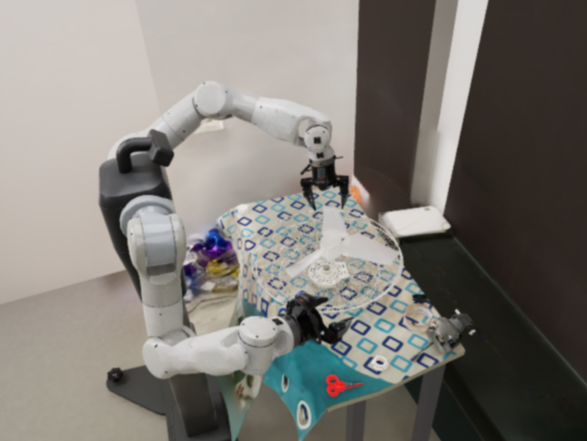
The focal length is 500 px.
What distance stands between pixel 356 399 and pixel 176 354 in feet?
1.558

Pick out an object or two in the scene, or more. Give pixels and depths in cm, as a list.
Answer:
- white rectangular box (414, 227): 194.6 cm
- grey fan motor (442, 340): 132.5 cm
- tape roll (410, 308): 148.0 cm
- white fan blade (361, 249): 160.3 cm

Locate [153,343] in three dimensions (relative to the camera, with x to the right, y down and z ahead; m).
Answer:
(-0.329, 0.290, 1.173)

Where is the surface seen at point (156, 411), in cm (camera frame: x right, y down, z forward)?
(-56.4, 78.9, 206.0)

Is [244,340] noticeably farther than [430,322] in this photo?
No

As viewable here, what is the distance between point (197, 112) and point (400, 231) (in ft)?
3.057

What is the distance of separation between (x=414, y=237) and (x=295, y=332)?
39.53 inches

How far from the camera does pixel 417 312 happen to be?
149.3cm

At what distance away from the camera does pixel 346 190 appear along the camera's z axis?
1522 mm

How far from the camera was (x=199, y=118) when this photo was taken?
4.648 feet

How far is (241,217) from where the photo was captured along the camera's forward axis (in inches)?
75.23

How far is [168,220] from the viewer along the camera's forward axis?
1121 millimetres

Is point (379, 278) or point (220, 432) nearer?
point (379, 278)

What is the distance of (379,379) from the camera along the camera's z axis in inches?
51.81

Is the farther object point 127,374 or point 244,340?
point 127,374

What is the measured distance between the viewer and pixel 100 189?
3.903 feet

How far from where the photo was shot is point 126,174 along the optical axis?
122.3 cm

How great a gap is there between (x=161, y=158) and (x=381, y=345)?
30.71 inches
